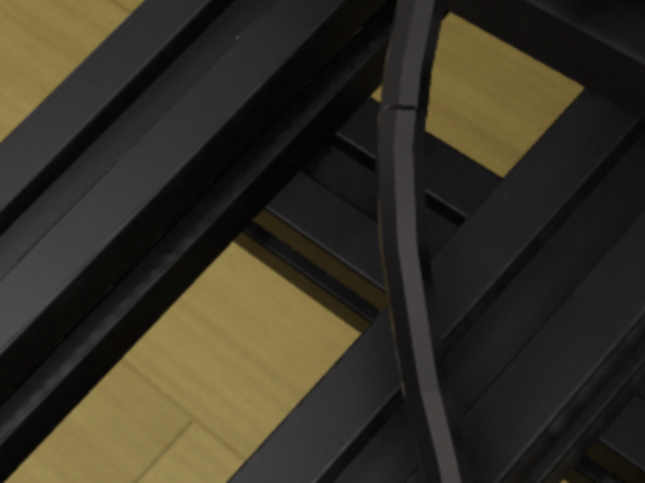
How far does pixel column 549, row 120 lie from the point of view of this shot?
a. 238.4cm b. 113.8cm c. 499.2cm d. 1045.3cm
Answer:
b
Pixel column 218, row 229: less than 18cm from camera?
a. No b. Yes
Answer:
a
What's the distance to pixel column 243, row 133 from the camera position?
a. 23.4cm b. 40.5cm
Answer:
a
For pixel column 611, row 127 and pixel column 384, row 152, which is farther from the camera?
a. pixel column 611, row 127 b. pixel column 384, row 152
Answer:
a
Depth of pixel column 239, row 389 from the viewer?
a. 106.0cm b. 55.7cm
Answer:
a
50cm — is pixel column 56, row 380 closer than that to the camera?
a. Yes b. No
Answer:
a
